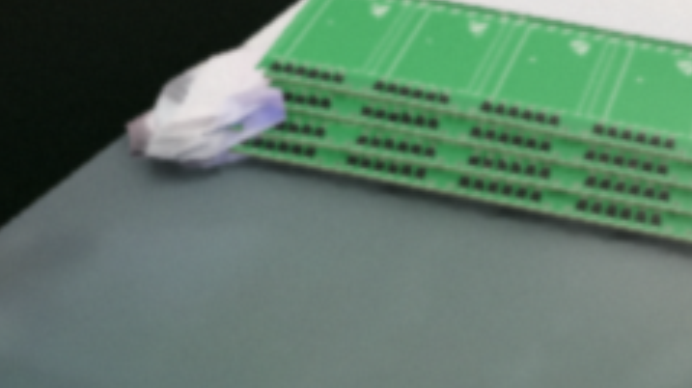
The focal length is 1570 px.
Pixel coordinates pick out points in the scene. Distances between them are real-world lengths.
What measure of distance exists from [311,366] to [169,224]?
3.24 inches

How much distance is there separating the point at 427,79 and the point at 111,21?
5.445 feet

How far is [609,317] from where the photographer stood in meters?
0.477

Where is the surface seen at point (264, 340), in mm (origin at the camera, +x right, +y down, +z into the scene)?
(-24, 43, 461)

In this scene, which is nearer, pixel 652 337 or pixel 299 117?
pixel 652 337

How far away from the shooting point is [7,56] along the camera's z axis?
2.075 m

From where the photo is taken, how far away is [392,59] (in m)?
0.569

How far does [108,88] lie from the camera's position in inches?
79.37

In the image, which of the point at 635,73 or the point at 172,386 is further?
the point at 635,73

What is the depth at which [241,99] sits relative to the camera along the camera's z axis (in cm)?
54.7

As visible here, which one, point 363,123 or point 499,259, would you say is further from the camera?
point 363,123

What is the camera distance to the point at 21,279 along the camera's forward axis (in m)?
0.480

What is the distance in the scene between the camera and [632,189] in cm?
51.4

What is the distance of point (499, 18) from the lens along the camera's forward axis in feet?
1.963

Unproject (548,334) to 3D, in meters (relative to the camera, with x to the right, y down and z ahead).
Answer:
(0.060, 0.041, 0.469)

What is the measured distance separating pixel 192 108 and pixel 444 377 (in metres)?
0.142

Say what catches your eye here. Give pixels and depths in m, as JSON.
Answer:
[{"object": "crumpled plastic bag", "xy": [204, 120], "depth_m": 0.536}, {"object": "green board", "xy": [609, 212], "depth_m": 0.509}]

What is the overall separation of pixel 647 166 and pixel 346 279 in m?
0.110
